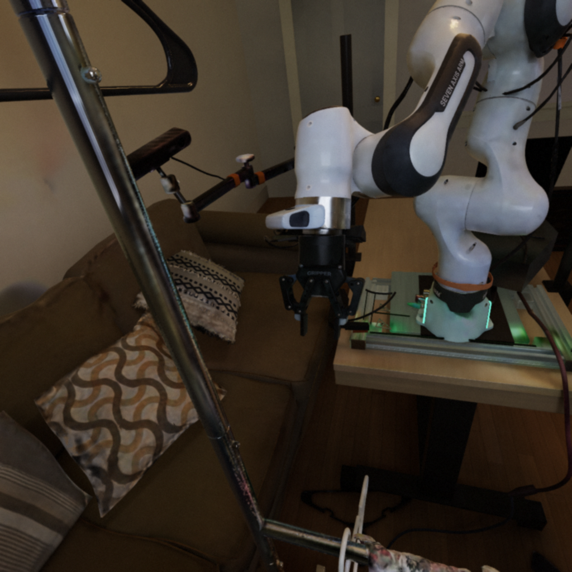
I'd like the distance from the camera to the clothes rack at pixel (122, 212). Report lengths in meters. Format: JSON
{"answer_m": 0.22}
Which is nearer to the camera, would you say: the patterned pillow at pixel (132, 389) or the black plastic hanger at pixel (179, 51)? Format: JSON
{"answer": "black plastic hanger"}
Work out whether pixel (106, 91) or the white plastic hanger at pixel (359, 523) is the more distant one. Format: JSON
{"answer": "white plastic hanger at pixel (359, 523)"}
Compare the depth of pixel (99, 568) and pixel (547, 554). Which is farther? Format: JSON
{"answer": "pixel (547, 554)"}
Which of pixel (82, 166) and pixel (152, 368) is at the greater distance from the camera? Format: JSON
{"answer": "pixel (82, 166)"}
